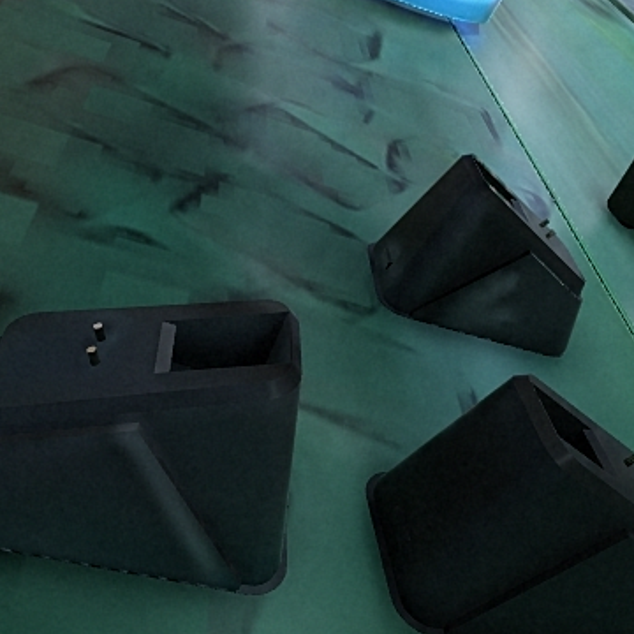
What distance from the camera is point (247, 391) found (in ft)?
0.442

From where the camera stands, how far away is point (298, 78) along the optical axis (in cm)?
38.3

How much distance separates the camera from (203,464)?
14.0 cm

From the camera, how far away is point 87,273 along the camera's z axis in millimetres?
211

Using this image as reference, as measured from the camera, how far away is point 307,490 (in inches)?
7.10

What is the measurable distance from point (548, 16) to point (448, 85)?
436 mm

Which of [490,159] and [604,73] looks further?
[604,73]

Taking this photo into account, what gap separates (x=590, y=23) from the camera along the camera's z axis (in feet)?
2.960

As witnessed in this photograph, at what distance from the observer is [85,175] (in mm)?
248

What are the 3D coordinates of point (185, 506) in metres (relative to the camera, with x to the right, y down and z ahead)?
(-0.023, 0.033, 0.142)

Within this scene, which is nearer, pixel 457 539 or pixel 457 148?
pixel 457 539

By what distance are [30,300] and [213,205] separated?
8.2 cm

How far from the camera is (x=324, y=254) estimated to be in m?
0.264

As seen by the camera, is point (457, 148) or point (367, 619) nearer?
point (367, 619)

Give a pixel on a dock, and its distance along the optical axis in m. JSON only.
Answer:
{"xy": [41, 451], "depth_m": 0.134}

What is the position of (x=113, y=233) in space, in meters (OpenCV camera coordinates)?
(-0.057, -0.024, 0.229)

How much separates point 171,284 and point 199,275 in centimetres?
1.1

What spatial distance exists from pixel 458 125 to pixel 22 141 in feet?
0.774
